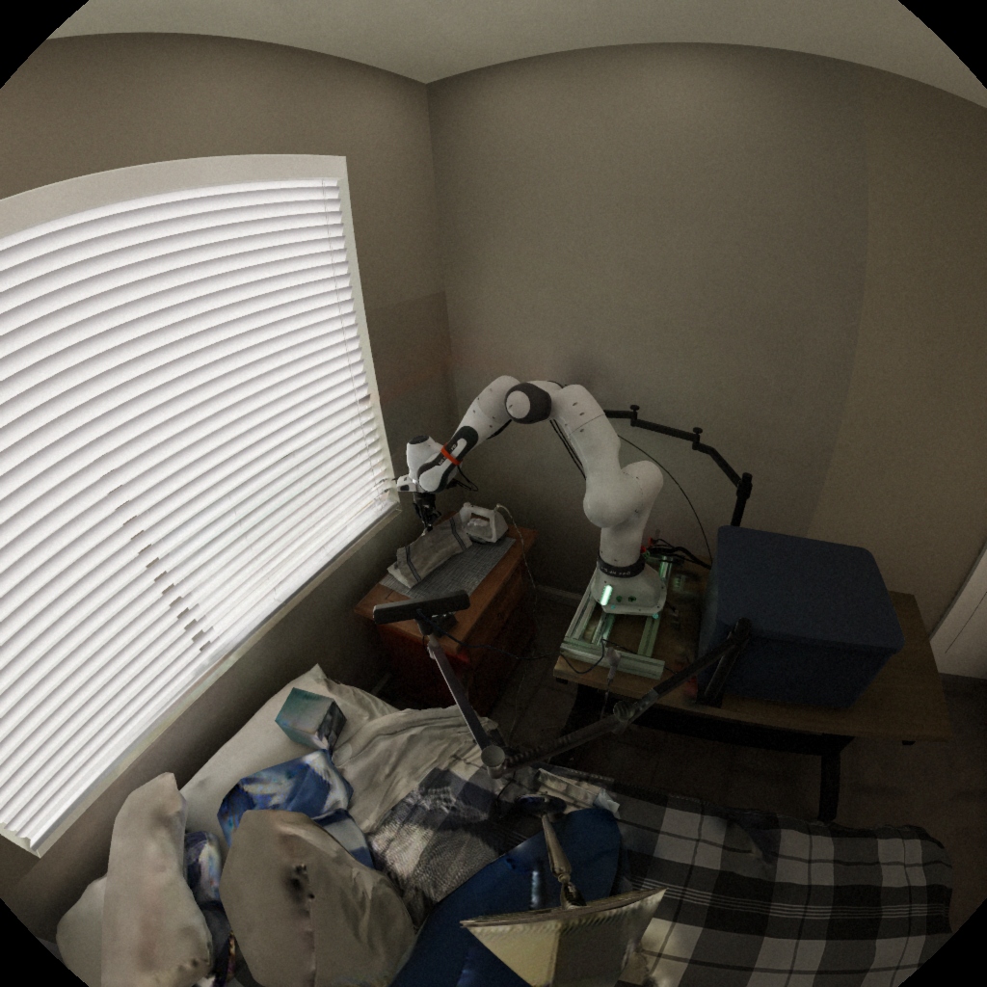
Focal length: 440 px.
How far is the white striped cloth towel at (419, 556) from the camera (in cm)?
170.2
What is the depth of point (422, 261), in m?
1.513
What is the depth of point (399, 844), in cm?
71.4
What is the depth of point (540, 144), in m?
1.196
